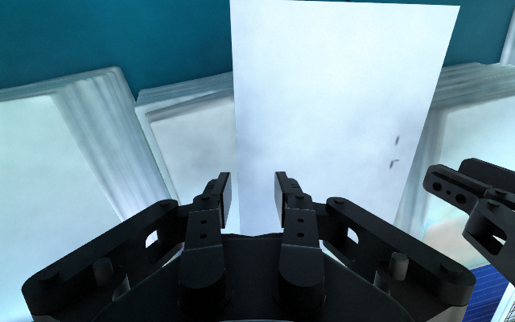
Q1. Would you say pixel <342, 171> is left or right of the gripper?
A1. right

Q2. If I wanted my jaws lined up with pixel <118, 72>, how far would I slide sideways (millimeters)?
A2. left 157

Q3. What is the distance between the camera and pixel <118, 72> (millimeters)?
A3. 268

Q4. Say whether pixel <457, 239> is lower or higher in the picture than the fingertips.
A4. lower

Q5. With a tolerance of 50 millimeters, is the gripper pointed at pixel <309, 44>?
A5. no

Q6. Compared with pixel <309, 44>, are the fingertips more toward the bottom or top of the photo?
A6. bottom

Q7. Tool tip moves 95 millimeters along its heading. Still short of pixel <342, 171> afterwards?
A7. no

